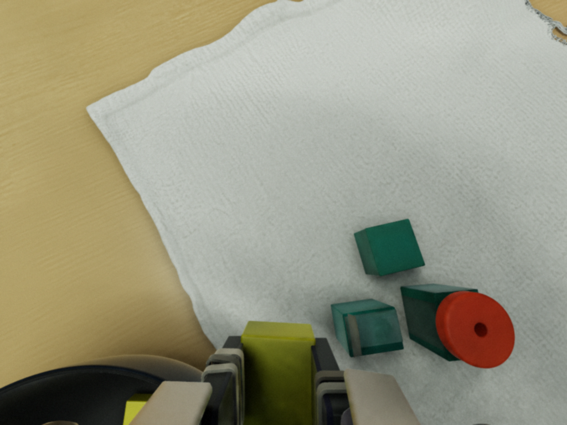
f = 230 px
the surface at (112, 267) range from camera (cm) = 17
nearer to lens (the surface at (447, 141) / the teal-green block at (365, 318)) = teal-green block at (365, 318)
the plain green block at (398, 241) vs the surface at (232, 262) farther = surface at (232, 262)
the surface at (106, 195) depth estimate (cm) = 18
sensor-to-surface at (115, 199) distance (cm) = 18
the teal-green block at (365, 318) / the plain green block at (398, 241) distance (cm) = 5
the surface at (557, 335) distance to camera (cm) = 16
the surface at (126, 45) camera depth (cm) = 22
